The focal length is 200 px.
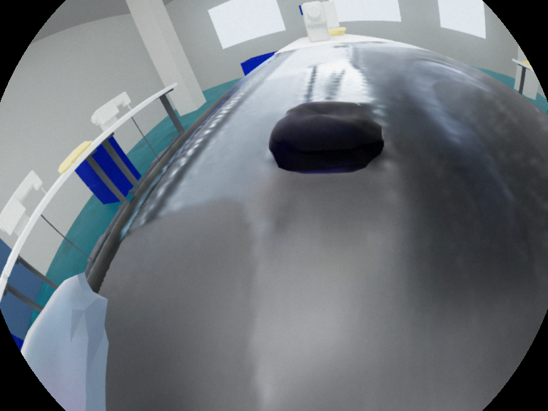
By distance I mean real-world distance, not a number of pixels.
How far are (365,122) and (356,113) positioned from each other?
0.045ft

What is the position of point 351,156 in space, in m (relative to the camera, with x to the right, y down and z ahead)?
(0.028, -0.018, 0.068)

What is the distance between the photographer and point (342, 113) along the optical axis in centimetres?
8.4

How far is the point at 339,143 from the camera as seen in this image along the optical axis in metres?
0.068

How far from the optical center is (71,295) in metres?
0.034

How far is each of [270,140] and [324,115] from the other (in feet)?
0.094

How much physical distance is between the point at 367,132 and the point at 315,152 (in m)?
0.023

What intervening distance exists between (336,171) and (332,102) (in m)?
0.053

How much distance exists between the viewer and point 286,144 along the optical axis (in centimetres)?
7.6

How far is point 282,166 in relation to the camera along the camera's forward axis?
0.256 feet

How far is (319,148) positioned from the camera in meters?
0.070

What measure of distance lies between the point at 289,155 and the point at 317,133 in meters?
0.014

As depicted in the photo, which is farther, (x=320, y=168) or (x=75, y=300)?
(x=320, y=168)

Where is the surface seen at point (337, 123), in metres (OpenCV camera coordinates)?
(0.026, -0.033, 0.074)

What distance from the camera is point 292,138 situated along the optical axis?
0.247 ft

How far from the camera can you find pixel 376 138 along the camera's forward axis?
2.59 inches

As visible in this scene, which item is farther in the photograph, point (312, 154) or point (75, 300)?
point (312, 154)

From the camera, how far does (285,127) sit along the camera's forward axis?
0.083 meters

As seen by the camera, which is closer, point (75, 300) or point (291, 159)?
point (75, 300)

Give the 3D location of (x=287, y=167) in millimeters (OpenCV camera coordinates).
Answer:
(5, -15, 76)
